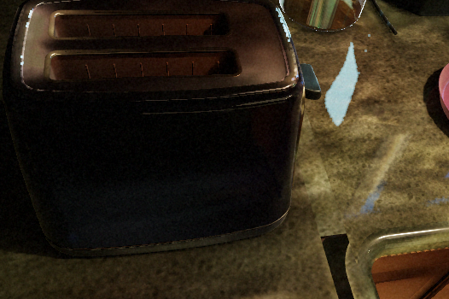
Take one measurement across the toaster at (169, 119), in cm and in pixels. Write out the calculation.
Actual size ≈ 21.8 cm
Opposite edges: (8, 126), (303, 114)
Size in pixels = √((303 - 8)² + (126 - 114)²) = 295 px
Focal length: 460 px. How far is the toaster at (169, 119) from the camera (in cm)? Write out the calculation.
Distance from the camera = focal length · actual size / size in pixels = 460 · 21.8 / 295 = 34.0 cm
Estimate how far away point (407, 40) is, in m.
0.725
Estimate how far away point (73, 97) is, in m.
0.321
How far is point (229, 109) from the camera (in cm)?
34.5
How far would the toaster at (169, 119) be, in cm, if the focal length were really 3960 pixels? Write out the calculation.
Distance from the camera = focal length · actual size / size in pixels = 3960 · 21.8 / 295 = 292.6 cm
